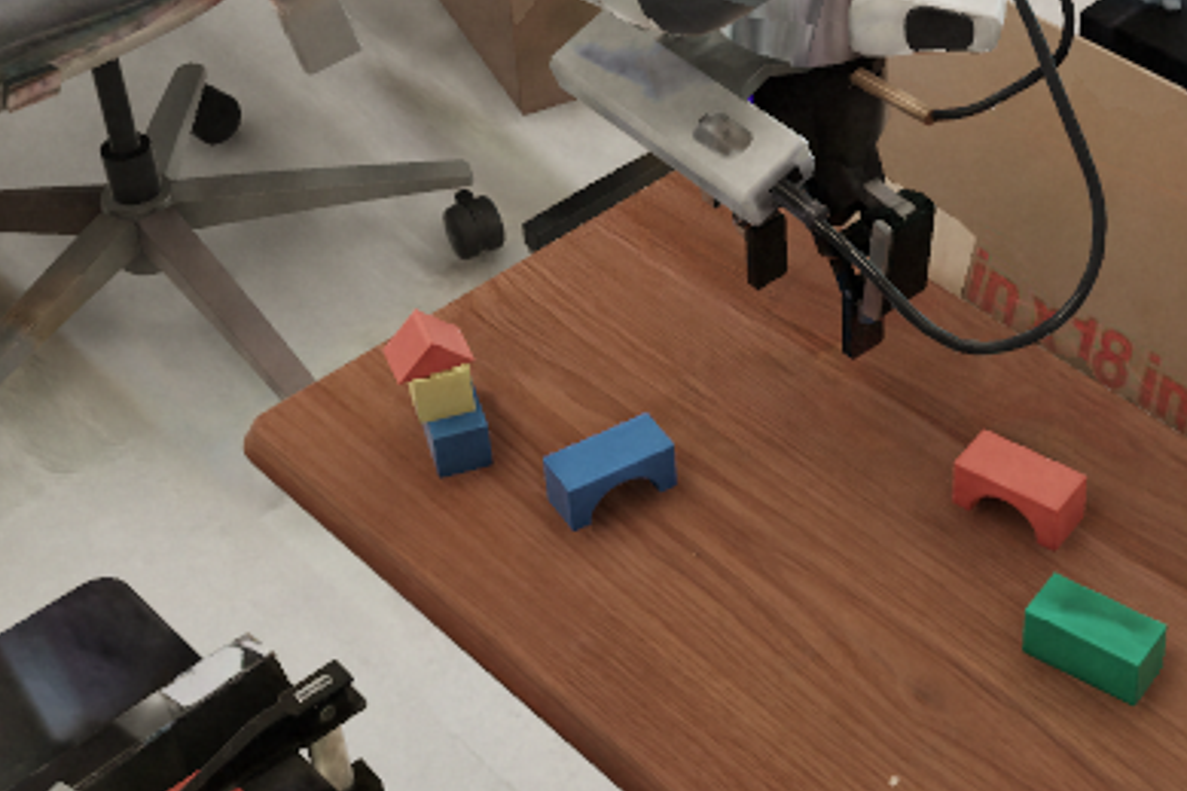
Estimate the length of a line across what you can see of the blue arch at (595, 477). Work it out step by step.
Actual size: about 6.8 cm
Edge pixels: (549, 498), (673, 442)
Apparent size = sqrt((673 - 549)^2 + (498 - 442)^2) = 136 px
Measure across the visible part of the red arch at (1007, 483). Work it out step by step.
Actual size: about 6.8 cm
Edge pixels: (955, 458), (1080, 518)
Apparent size = sqrt((1080 - 955)^2 + (518 - 458)^2) = 139 px
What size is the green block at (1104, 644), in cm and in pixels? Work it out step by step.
Actual size: about 6.6 cm
Edge pixels: (1028, 608), (1159, 670)
Apparent size = sqrt((1159 - 1028)^2 + (670 - 608)^2) = 145 px
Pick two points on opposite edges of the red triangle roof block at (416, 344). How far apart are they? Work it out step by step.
Actual size: about 4.0 cm
Edge pixels: (384, 355), (460, 330)
Apparent size = sqrt((460 - 384)^2 + (355 - 330)^2) = 80 px
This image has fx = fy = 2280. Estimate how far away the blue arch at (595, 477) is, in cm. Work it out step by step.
Depth = focal length * actual size / apparent size = 2280 * 6.8 / 136 = 114.0 cm
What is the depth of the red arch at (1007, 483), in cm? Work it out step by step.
Depth = focal length * actual size / apparent size = 2280 * 6.8 / 139 = 111.5 cm
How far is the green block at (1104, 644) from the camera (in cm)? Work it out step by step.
Depth = focal length * actual size / apparent size = 2280 * 6.6 / 145 = 103.8 cm
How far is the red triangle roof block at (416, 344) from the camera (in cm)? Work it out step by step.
Depth = focal length * actual size / apparent size = 2280 * 4.0 / 80 = 114.0 cm
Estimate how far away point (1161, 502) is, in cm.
114.5
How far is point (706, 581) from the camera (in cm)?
110.7
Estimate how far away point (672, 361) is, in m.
1.234
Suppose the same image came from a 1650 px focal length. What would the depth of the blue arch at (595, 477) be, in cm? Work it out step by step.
Depth = focal length * actual size / apparent size = 1650 * 6.8 / 136 = 82.5 cm
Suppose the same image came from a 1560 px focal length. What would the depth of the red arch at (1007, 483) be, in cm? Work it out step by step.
Depth = focal length * actual size / apparent size = 1560 * 6.8 / 139 = 76.3 cm
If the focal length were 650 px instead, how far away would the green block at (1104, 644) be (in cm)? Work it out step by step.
Depth = focal length * actual size / apparent size = 650 * 6.6 / 145 = 29.6 cm
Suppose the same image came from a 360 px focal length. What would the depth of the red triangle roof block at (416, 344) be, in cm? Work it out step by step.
Depth = focal length * actual size / apparent size = 360 * 4.0 / 80 = 18.0 cm
